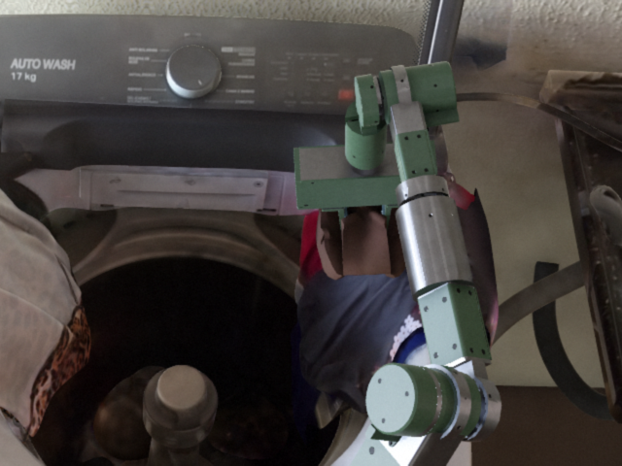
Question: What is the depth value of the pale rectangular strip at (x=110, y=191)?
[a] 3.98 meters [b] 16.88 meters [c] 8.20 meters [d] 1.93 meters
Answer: [d] 1.93 meters

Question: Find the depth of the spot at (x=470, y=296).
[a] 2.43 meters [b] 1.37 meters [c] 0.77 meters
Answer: [b] 1.37 meters

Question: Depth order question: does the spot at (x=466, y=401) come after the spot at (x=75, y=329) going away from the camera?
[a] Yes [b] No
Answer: [b] No

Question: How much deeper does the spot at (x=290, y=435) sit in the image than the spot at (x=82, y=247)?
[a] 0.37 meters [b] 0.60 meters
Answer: [a] 0.37 meters

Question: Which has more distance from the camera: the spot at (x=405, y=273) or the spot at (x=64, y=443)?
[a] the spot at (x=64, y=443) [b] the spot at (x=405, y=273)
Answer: [a] the spot at (x=64, y=443)

